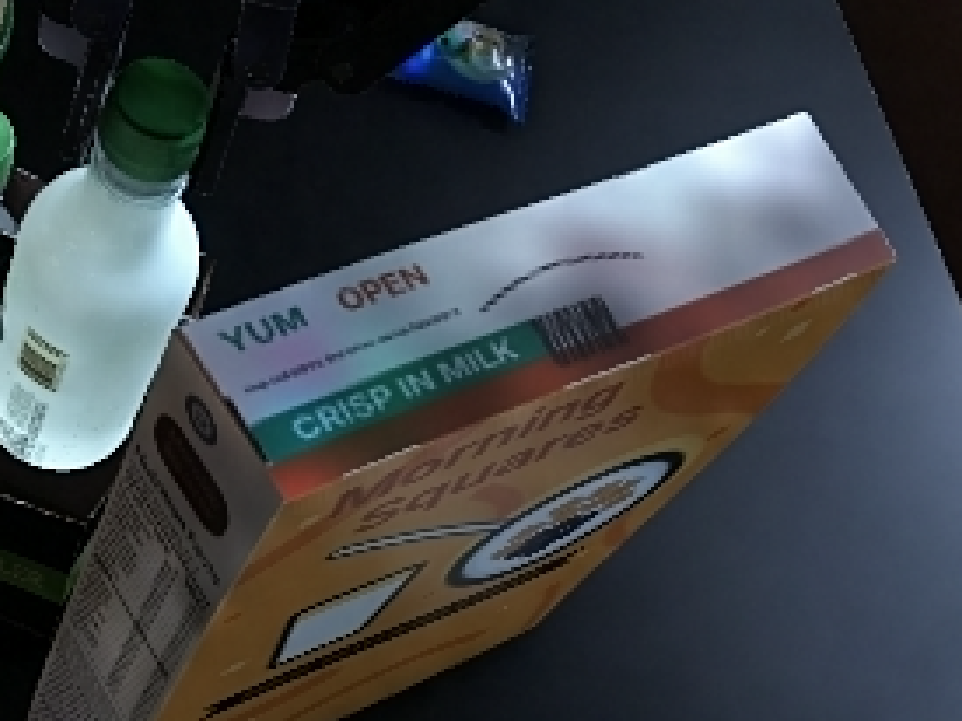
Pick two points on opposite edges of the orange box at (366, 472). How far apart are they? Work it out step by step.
Real span ≈ 25.7 cm
Endpoints: (62, 613), (881, 234)
Span in the image = √((881 − 62)² + (613 − 234)²) = 902 px
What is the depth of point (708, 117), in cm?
90.8
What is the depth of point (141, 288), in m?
0.506
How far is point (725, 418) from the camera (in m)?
0.572
